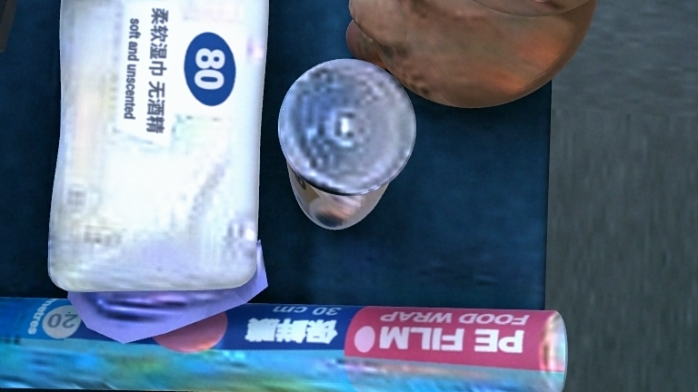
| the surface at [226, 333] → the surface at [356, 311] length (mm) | 68 |
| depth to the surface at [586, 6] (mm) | 678 |
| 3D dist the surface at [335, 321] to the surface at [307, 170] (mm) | 140 |
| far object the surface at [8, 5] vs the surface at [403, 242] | surface at [403, 242] |
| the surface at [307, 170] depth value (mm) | 589 |
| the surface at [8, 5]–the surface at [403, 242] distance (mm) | 247 |
